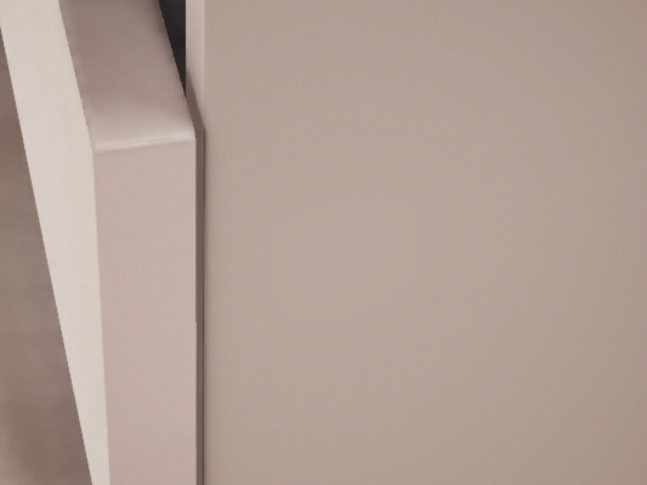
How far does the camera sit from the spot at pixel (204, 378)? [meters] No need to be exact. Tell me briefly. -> The camera is 0.42 meters from the spot at pixel (204, 378).
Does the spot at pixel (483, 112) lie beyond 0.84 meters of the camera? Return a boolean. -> false
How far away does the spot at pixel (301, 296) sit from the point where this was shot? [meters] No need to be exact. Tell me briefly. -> 0.41 meters from the camera.
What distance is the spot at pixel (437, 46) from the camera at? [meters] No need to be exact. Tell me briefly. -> It's roughly 0.37 meters from the lens.
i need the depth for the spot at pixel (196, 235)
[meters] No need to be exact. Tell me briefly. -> Its depth is about 0.40 meters.
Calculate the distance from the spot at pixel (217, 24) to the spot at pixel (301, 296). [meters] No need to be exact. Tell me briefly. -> It comes to 0.08 meters.
